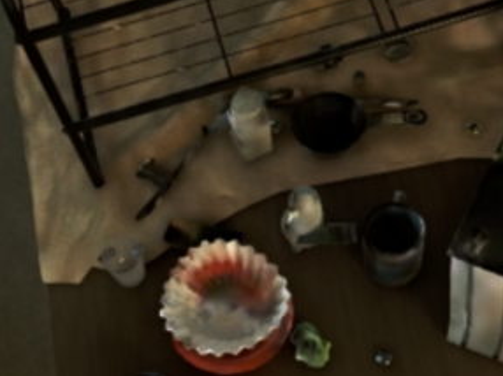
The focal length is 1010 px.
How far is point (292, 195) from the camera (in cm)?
116.3
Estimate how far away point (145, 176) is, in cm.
133.0
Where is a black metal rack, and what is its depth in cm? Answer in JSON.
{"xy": [53, 28], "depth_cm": 105.1}
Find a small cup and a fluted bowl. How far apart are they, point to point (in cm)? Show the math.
Small cup: at (116, 253), depth ~ 127.0 cm
Fluted bowl: at (204, 313), depth ~ 123.1 cm
Difference across the image ~ 13.3 cm
Depth difference = 127.0 - 123.1 = 3.9 cm
Total distance = sqrt(difference across the image**2 + depth difference**2) = sqrt(13.3**2 + 3.9**2) = 13.9 cm
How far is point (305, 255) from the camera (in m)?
1.261
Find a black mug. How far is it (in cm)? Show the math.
Pixel: (391, 260)
Opposite edges: (393, 200), (393, 286)
Span in the image = 286 - 200 = 86 px
Real span ~ 10.7 cm
Distance from the camera = focal length * real span / span in the image = 1010 * 10.7 / 86 = 125.7 cm
